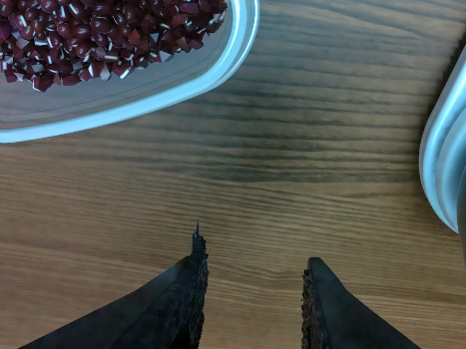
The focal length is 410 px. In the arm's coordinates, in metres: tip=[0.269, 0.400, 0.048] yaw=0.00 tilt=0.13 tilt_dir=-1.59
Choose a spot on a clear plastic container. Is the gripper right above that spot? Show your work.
Clear plastic container: pixel (233, 40)
Going straight down, the gripper lands at: (271, 109)
Gap right in the image ≈ -0.012 m
Gap up in the image ≈ 0.063 m
Image right, in the arm's axes = (cos(yaw), sin(yaw)) = (cos(0.00), sin(0.00)) = (1.000, 0.000)
Image up, in the arm's axes = (-sin(yaw), cos(yaw)) = (0.000, 1.000)
Move = gap right × image right + gap up × image up = -0.012 × (1.000, 0.000) + 0.063 × (0.000, 1.000) = (-0.012, 0.063) m
Goal = tip + move = (0.269, 0.400) + (-0.012, 0.063) = (0.257, 0.463) m
Distance to move = √((-0.012)² + 0.063²) = 0.064 m
Lined up (within 0.02 m)? 0.064 ≥ 0.02, so no
